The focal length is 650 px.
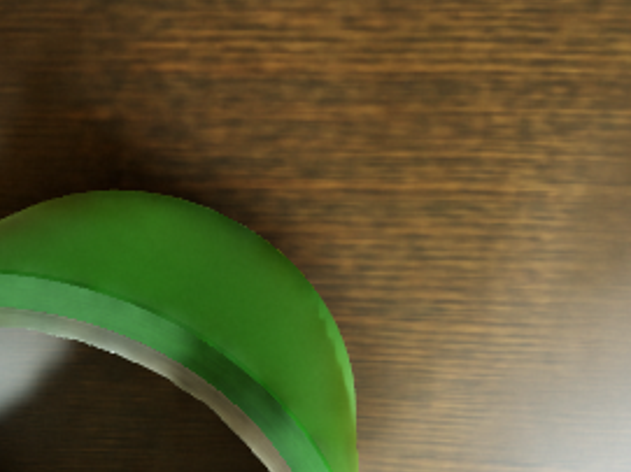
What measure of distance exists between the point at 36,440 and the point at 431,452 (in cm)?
8.2

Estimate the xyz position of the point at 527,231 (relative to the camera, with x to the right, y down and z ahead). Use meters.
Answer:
(0.040, -0.001, 0.121)

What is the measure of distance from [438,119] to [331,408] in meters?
0.06

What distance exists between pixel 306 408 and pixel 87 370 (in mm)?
66

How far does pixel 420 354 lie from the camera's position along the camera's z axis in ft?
0.42

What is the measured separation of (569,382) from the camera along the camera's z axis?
128mm

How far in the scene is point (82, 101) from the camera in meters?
0.12

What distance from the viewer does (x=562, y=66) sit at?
113 millimetres

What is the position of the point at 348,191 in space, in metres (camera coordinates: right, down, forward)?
(0.006, -0.008, 0.120)

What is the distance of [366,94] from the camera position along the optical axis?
0.12 m

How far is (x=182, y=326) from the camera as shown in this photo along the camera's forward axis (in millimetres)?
75

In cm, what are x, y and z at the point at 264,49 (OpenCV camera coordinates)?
(-0.9, -3.3, 11.4)

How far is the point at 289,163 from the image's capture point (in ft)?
0.39

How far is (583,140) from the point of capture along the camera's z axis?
116mm

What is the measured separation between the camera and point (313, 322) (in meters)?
0.11
